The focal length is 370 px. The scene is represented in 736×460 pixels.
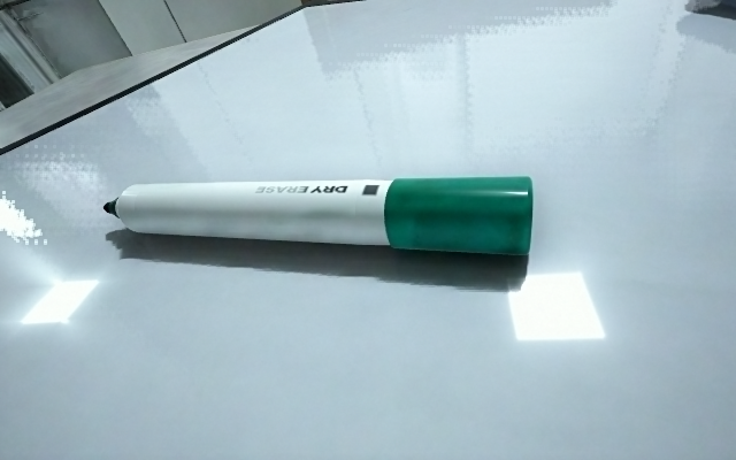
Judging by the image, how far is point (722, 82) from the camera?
126mm

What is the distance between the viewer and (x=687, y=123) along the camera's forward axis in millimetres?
114

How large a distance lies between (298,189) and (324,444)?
6.5 cm

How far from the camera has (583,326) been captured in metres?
0.075

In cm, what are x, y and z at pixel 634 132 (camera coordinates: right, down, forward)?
(8.5, -3.1, 11.7)

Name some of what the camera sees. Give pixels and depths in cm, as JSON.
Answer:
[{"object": "white marker", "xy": [347, 215], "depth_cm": 9.8}]

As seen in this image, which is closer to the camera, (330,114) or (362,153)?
(362,153)

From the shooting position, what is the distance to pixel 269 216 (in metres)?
0.107

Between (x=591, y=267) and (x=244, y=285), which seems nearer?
(x=591, y=267)

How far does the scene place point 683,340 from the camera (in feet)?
0.226

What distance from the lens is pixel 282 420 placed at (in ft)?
0.249

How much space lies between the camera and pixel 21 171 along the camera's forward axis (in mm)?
231

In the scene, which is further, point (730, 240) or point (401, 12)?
point (401, 12)

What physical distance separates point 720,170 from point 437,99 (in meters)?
0.103

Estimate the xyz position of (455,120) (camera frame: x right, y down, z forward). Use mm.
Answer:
(36, -45, 149)

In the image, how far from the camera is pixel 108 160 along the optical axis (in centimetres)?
21.1

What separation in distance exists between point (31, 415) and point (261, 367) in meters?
0.061

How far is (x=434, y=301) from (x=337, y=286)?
0.026 m
